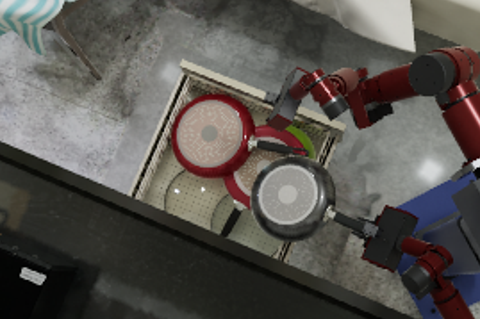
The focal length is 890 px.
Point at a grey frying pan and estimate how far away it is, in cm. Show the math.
Location: (300, 188)
Edge pixels: (304, 156), (310, 236)
Apparent span = sqrt((310 - 304)^2 + (236 - 156)^2) = 80 px
Physical span ≈ 21.3 cm
Distance from the camera = focal length * physical span / apparent span = 890 * 21.3 / 80 = 237.0 cm
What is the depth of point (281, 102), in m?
2.261
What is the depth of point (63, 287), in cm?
232.6
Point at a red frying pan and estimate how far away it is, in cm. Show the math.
Location: (213, 122)
Edge pixels: (225, 94), (243, 163)
Apparent span = sqrt((243 - 225)^2 + (163 - 94)^2) = 71 px
Physical span ≈ 21.7 cm
Distance from the camera = focal length * physical span / apparent span = 890 * 21.7 / 71 = 272.0 cm
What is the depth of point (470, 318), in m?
2.055
